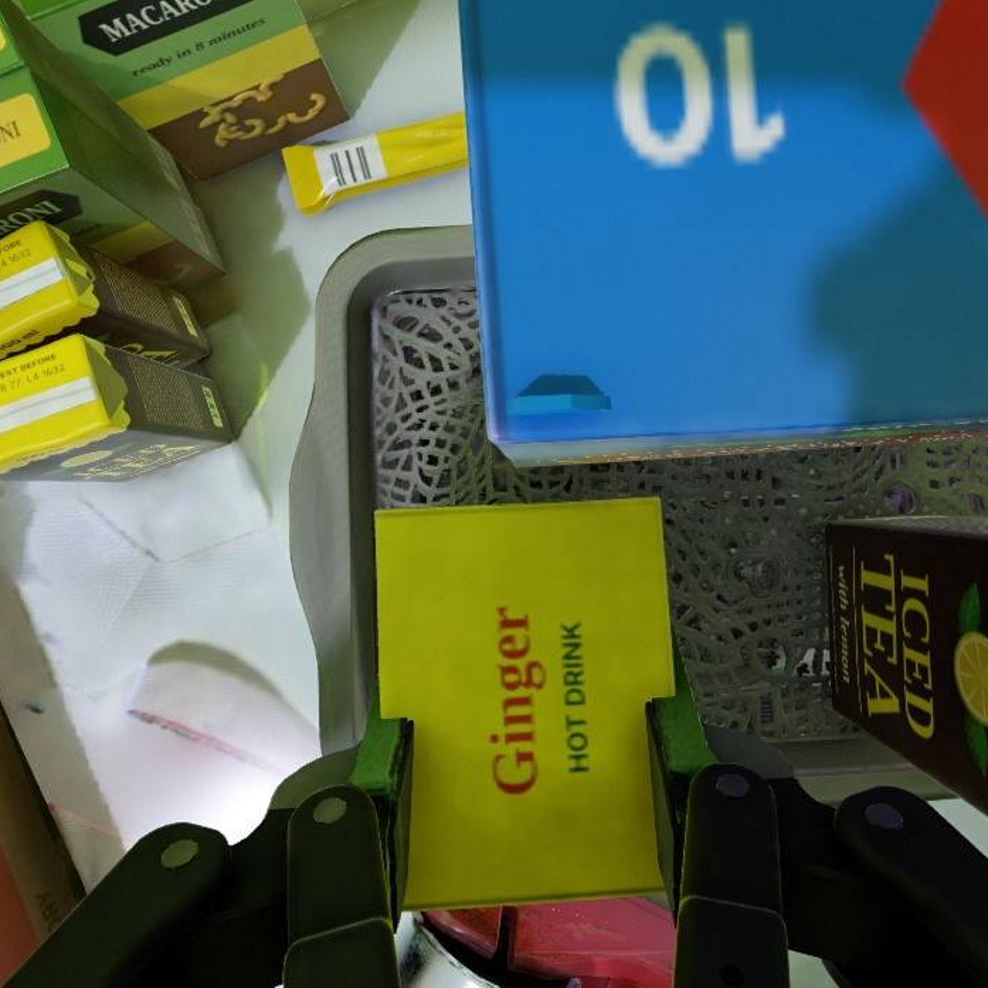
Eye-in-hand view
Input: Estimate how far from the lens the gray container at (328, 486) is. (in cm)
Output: Maybe 24.2 cm.
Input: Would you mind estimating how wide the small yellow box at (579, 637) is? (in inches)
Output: Approximately 1.9 in.
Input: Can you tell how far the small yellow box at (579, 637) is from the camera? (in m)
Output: It's roughly 0.130 m from the lens.
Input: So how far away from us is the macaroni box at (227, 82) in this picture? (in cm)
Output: Somewhere near 35.2 cm.
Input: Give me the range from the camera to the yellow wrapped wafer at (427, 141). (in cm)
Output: I'd estimate 40.4 cm.
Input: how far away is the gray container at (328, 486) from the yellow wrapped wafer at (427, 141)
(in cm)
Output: I'd say 23.6 cm.
